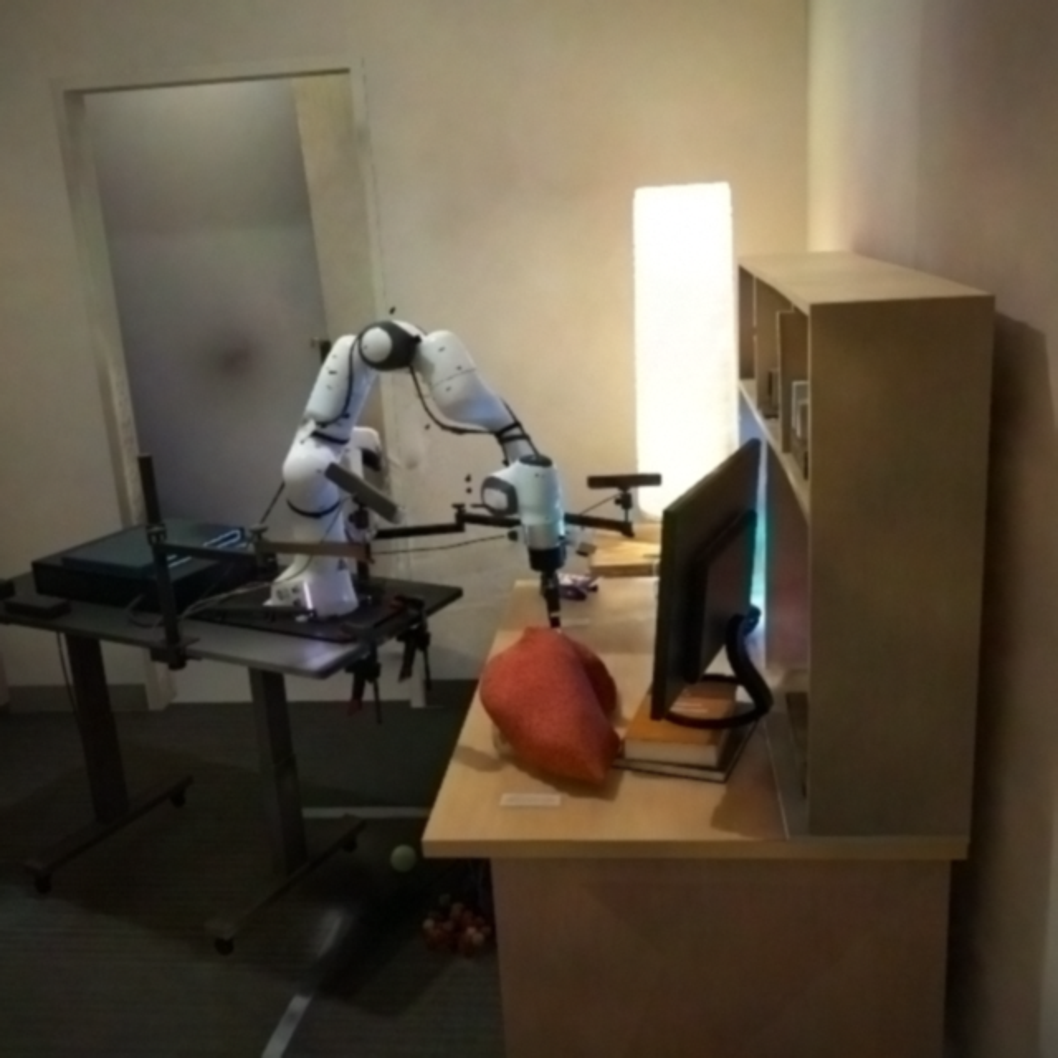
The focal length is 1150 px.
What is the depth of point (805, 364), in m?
1.864
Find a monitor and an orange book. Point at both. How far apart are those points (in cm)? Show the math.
Monitor: at (721, 526), depth ~ 189.9 cm
Orange book: at (678, 749), depth ~ 186.1 cm
Gap across the image ~ 36.9 cm
Depth gap = 189.9 - 186.1 = 3.8 cm
Straight-line distance = sqrt(gap across the image**2 + depth gap**2) = sqrt(36.9**2 + 3.8**2) = 37.1 cm
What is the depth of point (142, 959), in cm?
271.0
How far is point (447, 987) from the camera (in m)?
2.545
